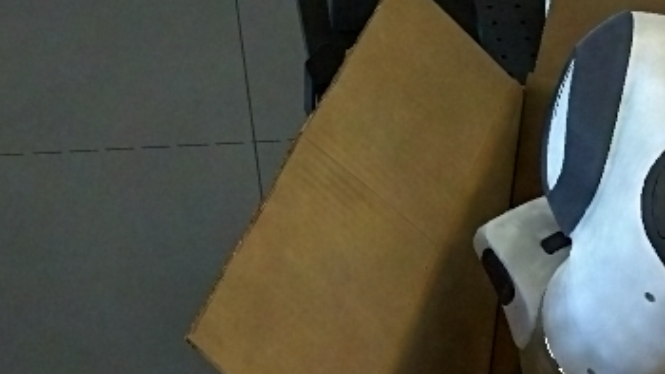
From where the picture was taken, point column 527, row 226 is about 82 cm away.
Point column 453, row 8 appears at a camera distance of 146 cm.
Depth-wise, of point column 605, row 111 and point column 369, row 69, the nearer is point column 605, row 111.
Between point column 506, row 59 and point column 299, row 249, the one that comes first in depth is point column 299, row 249.
